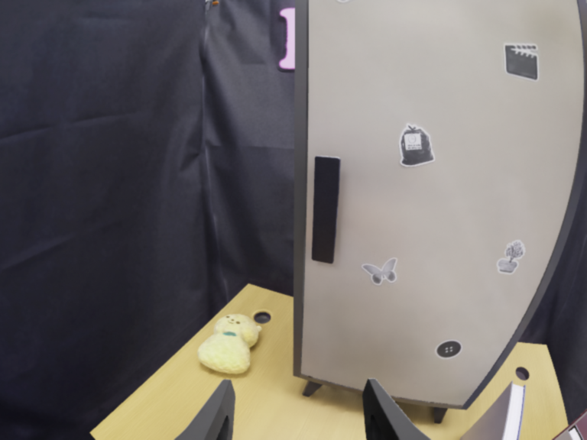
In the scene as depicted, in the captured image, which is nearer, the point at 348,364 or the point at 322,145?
the point at 322,145

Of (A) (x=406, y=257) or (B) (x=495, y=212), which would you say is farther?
(A) (x=406, y=257)

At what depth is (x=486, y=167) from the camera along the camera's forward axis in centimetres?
26.1

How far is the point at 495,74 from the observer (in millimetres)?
216

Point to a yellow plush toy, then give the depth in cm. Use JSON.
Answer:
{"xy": [235, 347], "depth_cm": 63.7}

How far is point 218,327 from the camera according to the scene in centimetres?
69.4

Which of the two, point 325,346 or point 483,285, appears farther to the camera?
point 325,346

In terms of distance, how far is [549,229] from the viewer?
0.243 meters

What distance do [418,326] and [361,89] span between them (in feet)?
1.155

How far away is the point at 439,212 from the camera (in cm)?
30.4

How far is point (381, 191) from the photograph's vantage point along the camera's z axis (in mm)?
325

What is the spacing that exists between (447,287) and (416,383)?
235 millimetres

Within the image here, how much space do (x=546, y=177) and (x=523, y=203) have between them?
0.047m

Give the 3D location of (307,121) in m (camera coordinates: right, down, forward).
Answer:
(0.018, -0.128, 0.333)

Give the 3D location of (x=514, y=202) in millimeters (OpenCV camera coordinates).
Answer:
(274, -21, 258)

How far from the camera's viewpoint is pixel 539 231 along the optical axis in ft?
0.823

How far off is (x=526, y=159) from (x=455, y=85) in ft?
0.407

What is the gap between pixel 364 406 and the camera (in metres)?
0.093
